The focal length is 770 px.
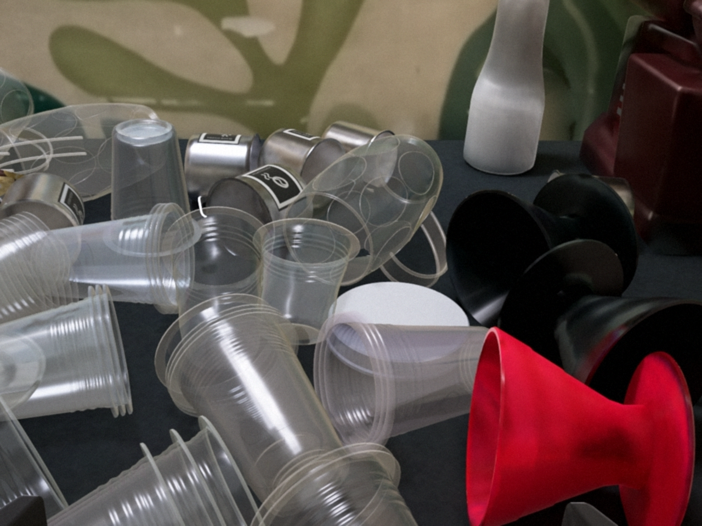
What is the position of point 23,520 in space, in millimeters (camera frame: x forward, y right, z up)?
(99, -42, -33)

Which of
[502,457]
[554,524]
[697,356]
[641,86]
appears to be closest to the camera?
[502,457]

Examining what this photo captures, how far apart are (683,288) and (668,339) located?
151 mm

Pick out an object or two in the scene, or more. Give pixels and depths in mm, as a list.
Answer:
- white bottle [511, 119]: 663 mm
- clear cup [85, 349]: 363 mm
- red coffee dripper [513, 458]: 295 mm

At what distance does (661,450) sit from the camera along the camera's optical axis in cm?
31.3

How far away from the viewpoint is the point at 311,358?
442mm

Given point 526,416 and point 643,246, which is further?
point 643,246

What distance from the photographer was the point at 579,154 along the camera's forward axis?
28.94 inches

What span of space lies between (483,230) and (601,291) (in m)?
0.089

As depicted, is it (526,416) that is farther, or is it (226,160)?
(226,160)

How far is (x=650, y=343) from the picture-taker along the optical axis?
16.06 inches

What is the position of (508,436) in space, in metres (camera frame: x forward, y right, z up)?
(0.294, 0.060, -0.066)

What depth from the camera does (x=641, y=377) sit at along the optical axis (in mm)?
352

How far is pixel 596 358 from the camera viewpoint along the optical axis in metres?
0.349

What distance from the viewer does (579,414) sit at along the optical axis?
31.2cm

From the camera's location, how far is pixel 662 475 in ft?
1.025

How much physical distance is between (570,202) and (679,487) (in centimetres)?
23.5

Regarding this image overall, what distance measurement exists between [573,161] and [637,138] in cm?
13.9
